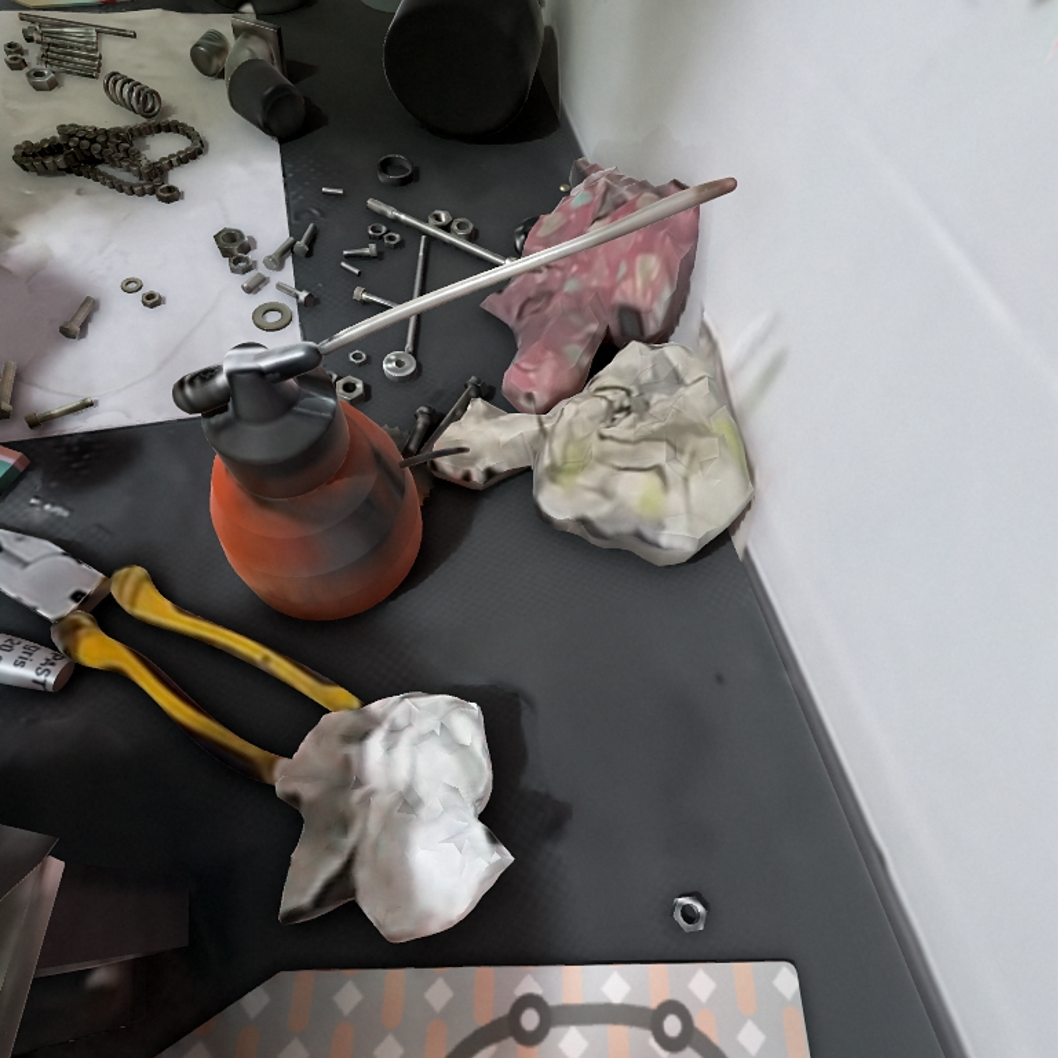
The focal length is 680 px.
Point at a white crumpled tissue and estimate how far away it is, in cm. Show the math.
Position in the image: (415, 803)
Opposite edges: (357, 709), (407, 940)
Span in the image = √((407 - 357)² + (940 - 709)²) = 236 px
Actual span ≈ 8.4 cm
Distance = focal length × actual span / span in the image = 680 × 8.4 / 236 = 24.2 cm
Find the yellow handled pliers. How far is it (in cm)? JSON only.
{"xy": [57, 595], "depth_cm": 29.9}
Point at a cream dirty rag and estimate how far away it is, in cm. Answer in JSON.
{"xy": [649, 423], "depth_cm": 33.5}
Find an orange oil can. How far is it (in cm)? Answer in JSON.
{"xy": [375, 543], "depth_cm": 28.0}
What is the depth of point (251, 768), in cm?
27.7
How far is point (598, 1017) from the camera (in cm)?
25.3
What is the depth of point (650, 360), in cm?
36.8
